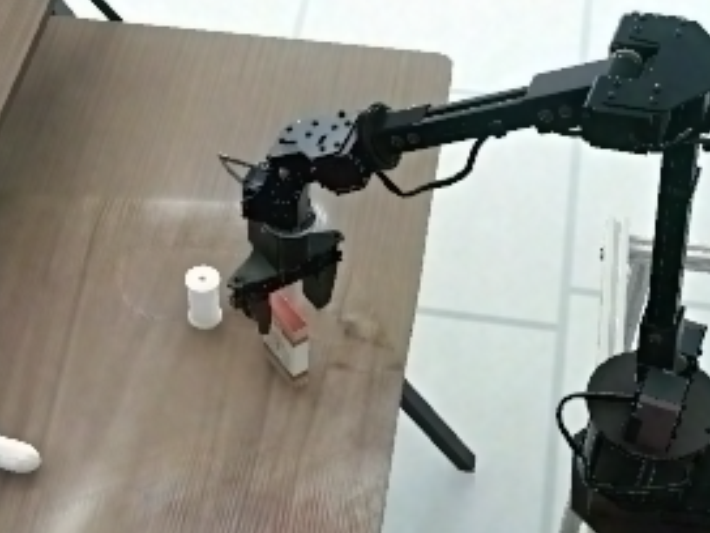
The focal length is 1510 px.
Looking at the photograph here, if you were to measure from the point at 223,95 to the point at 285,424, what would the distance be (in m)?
0.415

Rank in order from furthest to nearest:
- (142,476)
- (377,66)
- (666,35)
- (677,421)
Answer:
(377,66) → (142,476) → (677,421) → (666,35)

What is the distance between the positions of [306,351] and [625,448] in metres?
0.271

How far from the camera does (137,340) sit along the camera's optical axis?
130.1 cm

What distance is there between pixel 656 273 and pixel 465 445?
1071mm

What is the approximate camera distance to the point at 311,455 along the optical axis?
4.019 ft

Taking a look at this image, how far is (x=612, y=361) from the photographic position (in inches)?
46.57

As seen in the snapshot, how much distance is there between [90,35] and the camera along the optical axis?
157.9 centimetres

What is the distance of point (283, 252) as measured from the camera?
1165 mm

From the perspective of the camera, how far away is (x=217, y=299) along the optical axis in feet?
4.273

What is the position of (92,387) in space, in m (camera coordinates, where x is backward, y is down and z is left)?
(-1.264, 0.102, 0.222)

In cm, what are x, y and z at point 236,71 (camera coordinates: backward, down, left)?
(-154.5, -19.7, 12.1)

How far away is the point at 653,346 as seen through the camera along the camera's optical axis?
3.612 feet

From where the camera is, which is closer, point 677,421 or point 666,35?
point 666,35

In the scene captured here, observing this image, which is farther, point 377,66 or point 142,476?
point 377,66

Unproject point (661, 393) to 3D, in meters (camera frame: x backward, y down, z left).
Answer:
(-1.103, 0.091, -0.218)

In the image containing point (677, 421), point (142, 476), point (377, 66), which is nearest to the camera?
point (677, 421)

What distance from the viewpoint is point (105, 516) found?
117.7 centimetres

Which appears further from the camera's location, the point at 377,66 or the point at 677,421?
the point at 377,66

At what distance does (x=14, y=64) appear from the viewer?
1332 millimetres

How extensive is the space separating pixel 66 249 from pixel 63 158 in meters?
0.122

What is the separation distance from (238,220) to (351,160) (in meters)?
0.374

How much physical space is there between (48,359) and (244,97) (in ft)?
1.226
